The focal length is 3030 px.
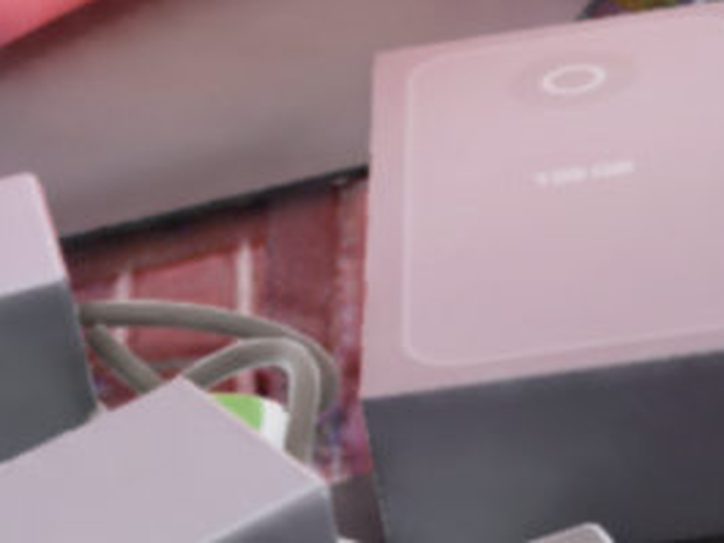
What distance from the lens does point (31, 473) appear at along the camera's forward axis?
55.2 cm

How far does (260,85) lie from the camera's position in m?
0.80

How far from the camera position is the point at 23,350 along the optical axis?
64.3 cm

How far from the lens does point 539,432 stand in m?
0.58

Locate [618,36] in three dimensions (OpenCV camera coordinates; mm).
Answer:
(59, -54, 704)

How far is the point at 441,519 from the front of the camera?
58.8cm

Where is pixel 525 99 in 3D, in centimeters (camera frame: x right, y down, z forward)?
(3.7, -3.9, 68.3)

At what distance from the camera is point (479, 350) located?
0.58 metres

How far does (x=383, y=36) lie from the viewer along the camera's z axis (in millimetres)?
813

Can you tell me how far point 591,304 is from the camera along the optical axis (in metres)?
0.59

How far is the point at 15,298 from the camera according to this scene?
2.087 feet

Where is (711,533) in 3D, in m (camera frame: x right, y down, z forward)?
(0.068, 0.051, 0.588)

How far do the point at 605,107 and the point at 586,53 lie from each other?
31 millimetres
